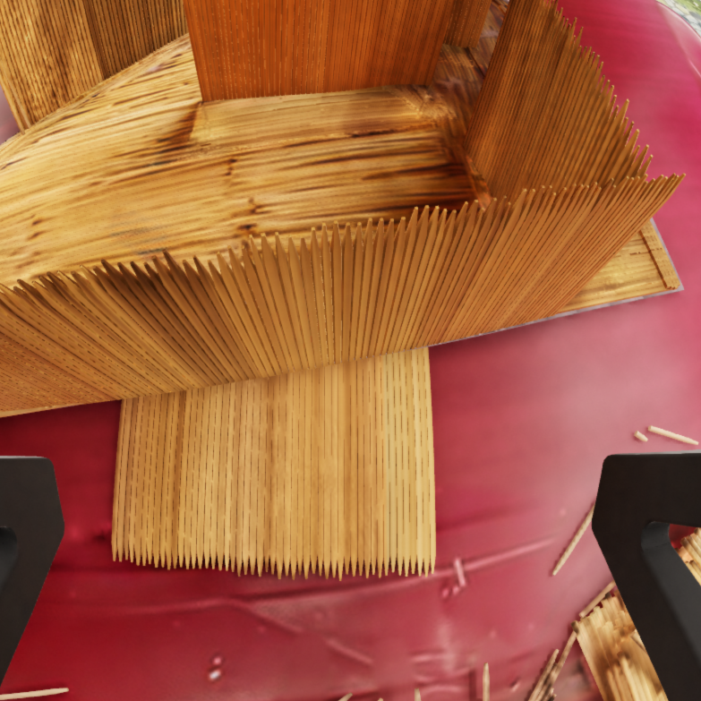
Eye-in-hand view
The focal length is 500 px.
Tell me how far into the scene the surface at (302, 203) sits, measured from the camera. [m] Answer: 0.134 metres
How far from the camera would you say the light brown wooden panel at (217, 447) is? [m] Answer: 0.116 metres
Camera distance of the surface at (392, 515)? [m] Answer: 0.115 metres
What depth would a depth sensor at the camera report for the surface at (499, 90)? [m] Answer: 0.118 metres
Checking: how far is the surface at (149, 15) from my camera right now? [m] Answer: 0.138 metres
